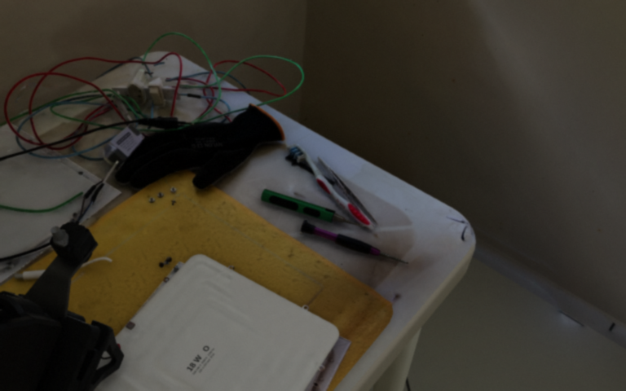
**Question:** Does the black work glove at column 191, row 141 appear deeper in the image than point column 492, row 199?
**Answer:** no

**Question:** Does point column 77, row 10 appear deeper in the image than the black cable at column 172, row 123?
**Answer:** yes

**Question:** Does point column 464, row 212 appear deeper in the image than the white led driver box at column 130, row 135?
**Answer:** yes

